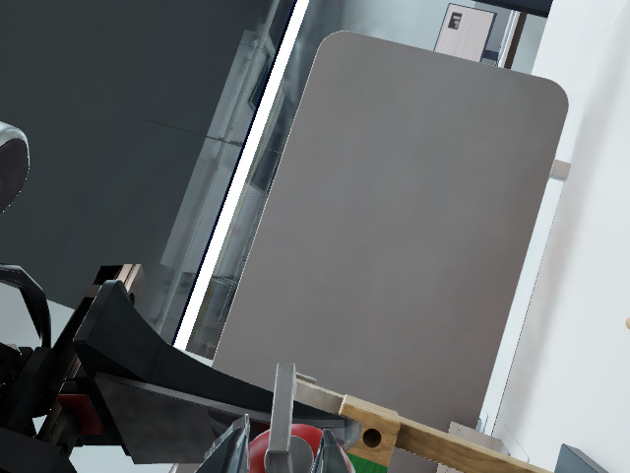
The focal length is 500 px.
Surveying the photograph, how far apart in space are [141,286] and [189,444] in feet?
0.229

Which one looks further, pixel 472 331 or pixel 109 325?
pixel 472 331

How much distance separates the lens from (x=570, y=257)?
47.2 centimetres

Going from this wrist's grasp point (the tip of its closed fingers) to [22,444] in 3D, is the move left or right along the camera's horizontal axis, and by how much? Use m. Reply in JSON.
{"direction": "left", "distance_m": 0.065}

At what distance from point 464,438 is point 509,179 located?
0.986ft

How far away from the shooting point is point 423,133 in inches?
24.17

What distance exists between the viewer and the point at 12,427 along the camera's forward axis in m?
0.136

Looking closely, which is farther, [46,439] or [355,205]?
[355,205]

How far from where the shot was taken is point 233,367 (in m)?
0.618

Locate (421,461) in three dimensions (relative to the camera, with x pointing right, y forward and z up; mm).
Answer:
(123, 567, -259)

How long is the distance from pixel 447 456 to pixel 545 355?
233 mm

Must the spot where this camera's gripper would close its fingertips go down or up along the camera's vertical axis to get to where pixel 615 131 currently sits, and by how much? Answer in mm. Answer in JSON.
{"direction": "up", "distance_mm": 143}

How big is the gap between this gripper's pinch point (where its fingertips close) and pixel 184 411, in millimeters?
50

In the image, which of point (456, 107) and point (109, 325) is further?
point (456, 107)

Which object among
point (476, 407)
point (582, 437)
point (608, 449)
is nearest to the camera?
point (608, 449)

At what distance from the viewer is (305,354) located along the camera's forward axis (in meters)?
0.605

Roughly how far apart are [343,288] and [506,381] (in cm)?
22.0

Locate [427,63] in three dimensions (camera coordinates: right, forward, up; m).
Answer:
(0.143, 0.624, 0.219)

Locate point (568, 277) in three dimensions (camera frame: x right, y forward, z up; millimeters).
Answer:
(240, 460, -39)

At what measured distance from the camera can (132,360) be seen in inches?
5.64

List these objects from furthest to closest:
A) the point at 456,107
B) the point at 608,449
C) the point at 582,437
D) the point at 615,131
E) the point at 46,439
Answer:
the point at 456,107, the point at 615,131, the point at 582,437, the point at 608,449, the point at 46,439

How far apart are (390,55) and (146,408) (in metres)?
0.581

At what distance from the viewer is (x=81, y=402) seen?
0.148 meters

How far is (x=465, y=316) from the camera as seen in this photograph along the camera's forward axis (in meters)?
0.578

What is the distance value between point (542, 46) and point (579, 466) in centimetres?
121.6

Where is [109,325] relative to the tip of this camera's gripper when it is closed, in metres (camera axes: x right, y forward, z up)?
(-0.051, 0.040, 0.020)

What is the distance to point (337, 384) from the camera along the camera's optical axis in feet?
1.948
